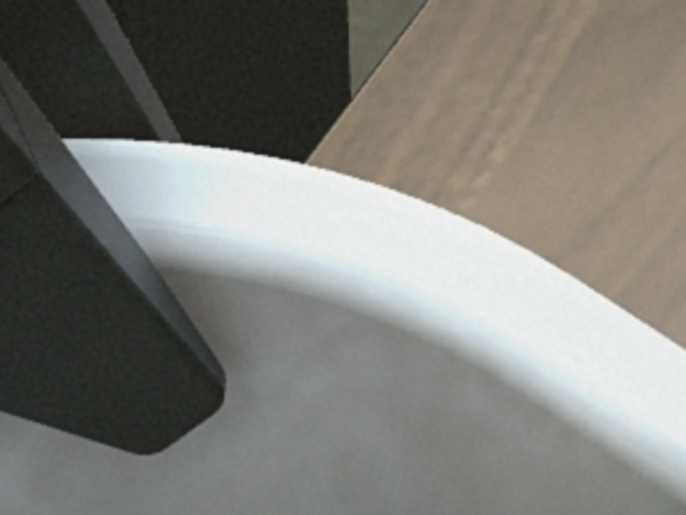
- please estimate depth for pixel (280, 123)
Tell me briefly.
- Around 125.0 cm.
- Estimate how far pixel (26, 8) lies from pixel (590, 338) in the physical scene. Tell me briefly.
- approx 6.7 cm
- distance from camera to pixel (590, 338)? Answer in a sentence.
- Pixel (590, 338) sits about 32.0 cm away.
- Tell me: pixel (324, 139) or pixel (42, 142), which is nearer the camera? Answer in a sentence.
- Pixel (42, 142) is the nearer one.
